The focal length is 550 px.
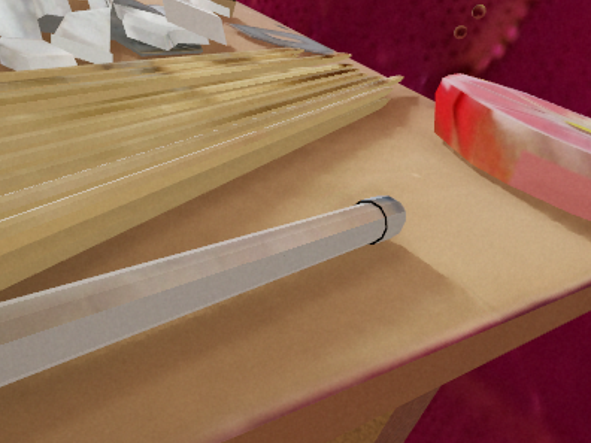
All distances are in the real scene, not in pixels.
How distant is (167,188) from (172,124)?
2.7cm

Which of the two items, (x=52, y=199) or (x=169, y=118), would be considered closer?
(x=52, y=199)

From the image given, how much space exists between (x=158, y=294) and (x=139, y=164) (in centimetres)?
3.8

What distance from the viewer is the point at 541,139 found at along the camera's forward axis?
0.176 metres

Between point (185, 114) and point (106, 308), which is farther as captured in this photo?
point (185, 114)

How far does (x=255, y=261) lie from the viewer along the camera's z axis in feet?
0.255

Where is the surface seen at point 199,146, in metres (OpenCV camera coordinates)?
(-0.020, -0.015, 0.112)

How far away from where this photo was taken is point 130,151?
9.9cm

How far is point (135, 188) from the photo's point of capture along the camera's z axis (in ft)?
0.285

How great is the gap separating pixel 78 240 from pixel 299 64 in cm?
17.2

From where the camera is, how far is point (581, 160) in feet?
0.565

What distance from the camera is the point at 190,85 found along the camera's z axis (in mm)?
156

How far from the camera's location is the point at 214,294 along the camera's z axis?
0.235 ft

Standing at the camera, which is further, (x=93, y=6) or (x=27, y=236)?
(x=93, y=6)

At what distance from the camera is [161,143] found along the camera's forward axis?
0.107 metres

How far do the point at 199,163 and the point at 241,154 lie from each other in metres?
0.018

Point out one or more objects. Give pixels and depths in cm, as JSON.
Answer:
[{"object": "round pink compartment box", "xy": [530, 130], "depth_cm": 17.6}]

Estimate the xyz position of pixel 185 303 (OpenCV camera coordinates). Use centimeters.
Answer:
(-1.4, 1.0, 6.7)
